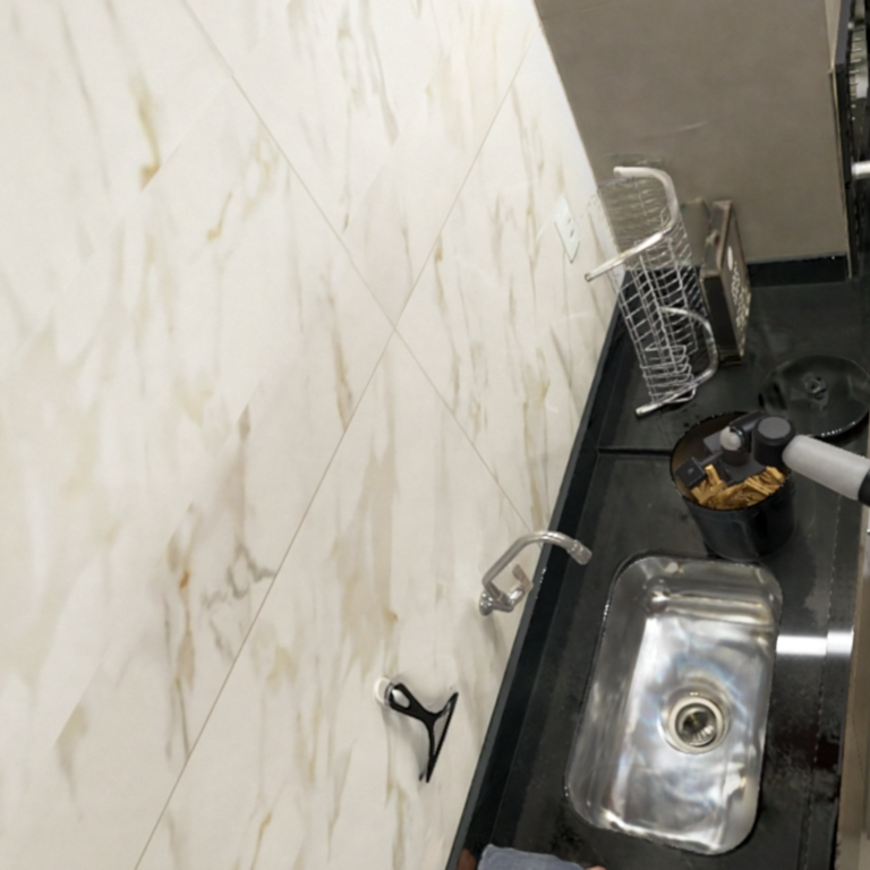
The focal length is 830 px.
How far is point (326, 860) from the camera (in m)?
1.103
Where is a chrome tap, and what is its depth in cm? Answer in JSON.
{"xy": [489, 594], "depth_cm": 141.9}
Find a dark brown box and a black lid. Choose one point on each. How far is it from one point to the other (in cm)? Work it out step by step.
Dark brown box: pixel (718, 250), depth ≈ 172.1 cm
Black lid: pixel (805, 390), depth ≈ 175.0 cm
Gap in the image plane ≈ 34.4 cm
Depth gap = 175.0 − 172.1 = 2.9 cm
Straight-line distance = √(gap in the image plane² + depth gap²) = √(34.4² + 2.9²) = 34.5 cm
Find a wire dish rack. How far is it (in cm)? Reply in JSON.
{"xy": [621, 258], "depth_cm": 158.7}
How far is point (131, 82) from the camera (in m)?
0.813
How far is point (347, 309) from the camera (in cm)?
111.6
